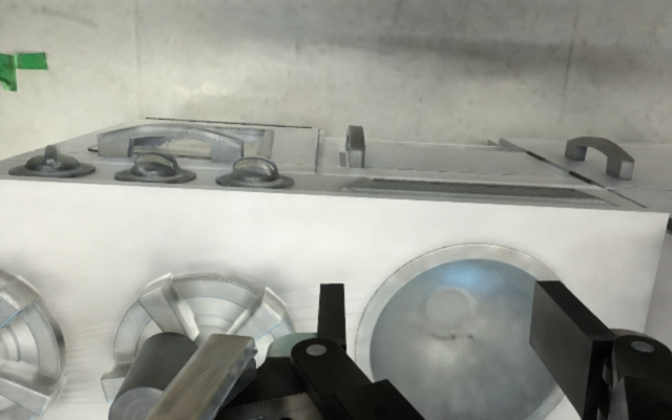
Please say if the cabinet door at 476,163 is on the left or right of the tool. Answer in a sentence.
The lateral correction needed for the cabinet door at 476,163 is to the right.
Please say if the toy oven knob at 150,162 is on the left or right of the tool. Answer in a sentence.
The lateral correction needed for the toy oven knob at 150,162 is to the left.
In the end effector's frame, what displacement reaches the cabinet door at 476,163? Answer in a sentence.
The hand-frame displacement from the fingertips to the cabinet door at 476,163 is 11.1 cm to the right, 3.0 cm down and 38.5 cm forward.
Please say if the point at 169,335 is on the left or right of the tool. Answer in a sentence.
The lateral correction needed for the point at 169,335 is to the left.
